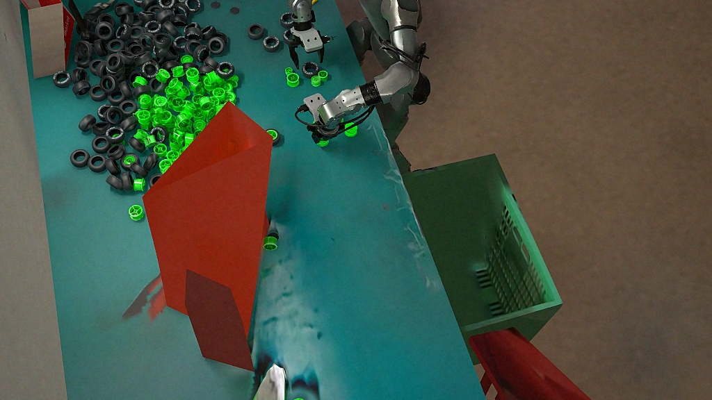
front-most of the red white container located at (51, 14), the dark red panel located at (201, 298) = the dark red panel
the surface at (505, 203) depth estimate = 9 ft
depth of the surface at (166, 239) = 6 ft
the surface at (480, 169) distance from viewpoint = 9 ft
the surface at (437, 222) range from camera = 9 ft
